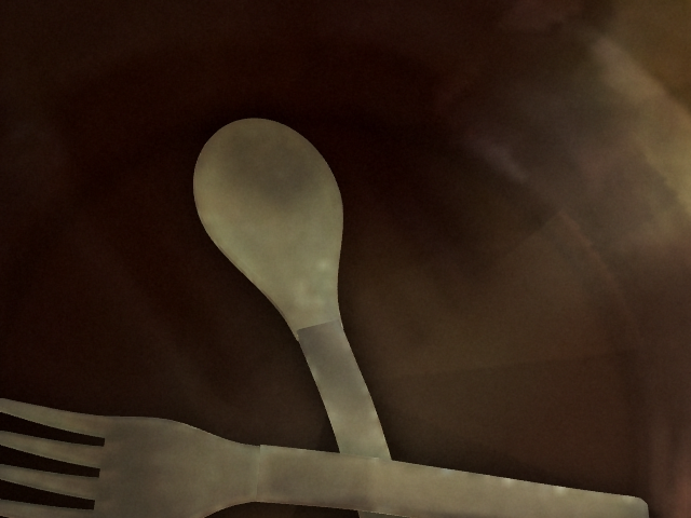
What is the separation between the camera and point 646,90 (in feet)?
0.77

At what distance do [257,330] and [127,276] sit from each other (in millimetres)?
33

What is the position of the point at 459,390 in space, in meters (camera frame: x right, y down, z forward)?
(0.028, 0.032, 0.217)

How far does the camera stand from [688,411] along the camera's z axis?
0.22 m

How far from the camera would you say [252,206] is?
22.5 cm

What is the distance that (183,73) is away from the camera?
0.751 feet

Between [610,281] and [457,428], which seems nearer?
[457,428]

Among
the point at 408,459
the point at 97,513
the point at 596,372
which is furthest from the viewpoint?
the point at 596,372

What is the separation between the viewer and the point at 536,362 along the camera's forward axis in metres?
0.23

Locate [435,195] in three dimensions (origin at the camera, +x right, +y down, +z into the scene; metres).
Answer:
(0.024, -0.017, 0.241)

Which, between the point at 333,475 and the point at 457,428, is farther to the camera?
the point at 457,428

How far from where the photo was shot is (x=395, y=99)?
24.5cm

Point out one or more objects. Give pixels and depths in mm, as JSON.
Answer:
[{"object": "cream fork", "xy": [180, 463], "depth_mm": 189}, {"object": "spoon", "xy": [296, 205], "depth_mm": 227}]

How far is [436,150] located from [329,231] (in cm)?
4.5

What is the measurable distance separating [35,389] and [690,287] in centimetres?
16.0

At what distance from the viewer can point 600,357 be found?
22.9 cm

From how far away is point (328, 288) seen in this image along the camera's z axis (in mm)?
212

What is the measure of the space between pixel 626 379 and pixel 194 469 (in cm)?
11.2
